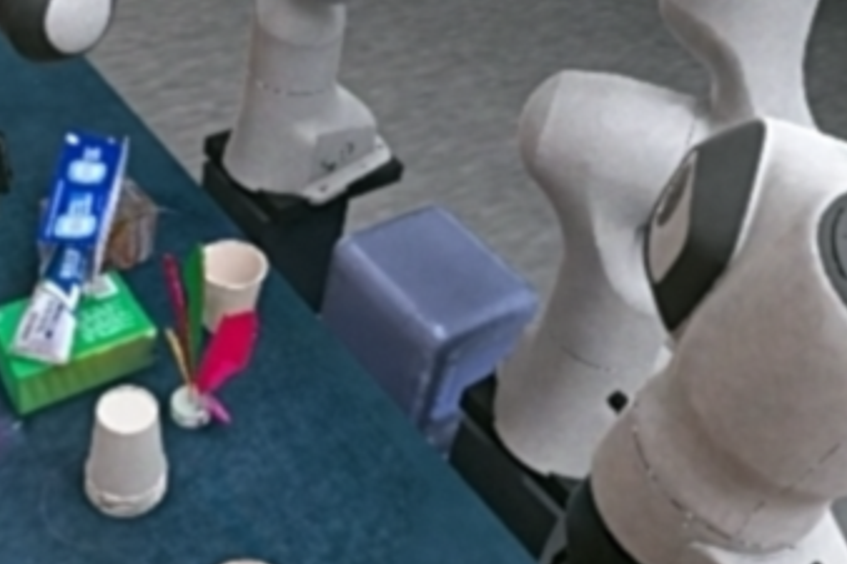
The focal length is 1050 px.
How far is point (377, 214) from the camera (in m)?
2.544
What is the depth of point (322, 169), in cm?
131.7
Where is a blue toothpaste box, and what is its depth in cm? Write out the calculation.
Position in the image: (91, 174)
Endpoints: (48, 203), (109, 218)
Span in pixels = sqrt((109 - 48)^2 + (218 - 203)^2) = 63 px
Actual span ≈ 6.8 cm
Depth = focal length * actual span / span in pixels = 1050 * 6.8 / 63 = 113.3 cm
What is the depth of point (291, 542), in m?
0.946
